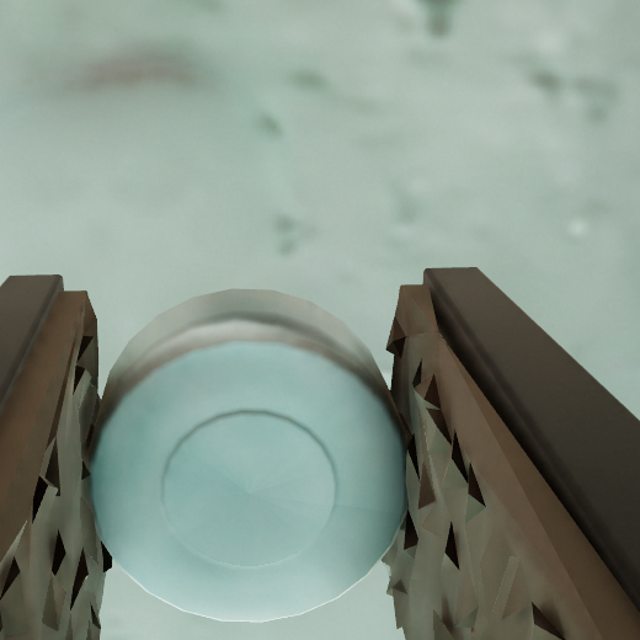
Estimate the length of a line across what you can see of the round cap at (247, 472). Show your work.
Physical size ≈ 2.4 cm
Opposite edges: (247, 289), (247, 621)
Size in pixels = 621 - 289 = 332 px
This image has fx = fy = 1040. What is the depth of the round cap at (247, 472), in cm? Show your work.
Distance = focal length · physical size / size in pixels = 1040 · 2.4 / 332 = 7.5 cm
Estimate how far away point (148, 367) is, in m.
0.069
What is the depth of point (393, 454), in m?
0.070
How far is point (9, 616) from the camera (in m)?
0.045
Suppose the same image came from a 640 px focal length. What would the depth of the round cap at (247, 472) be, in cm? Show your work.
Distance = focal length · physical size / size in pixels = 640 · 2.4 / 332 = 4.6 cm
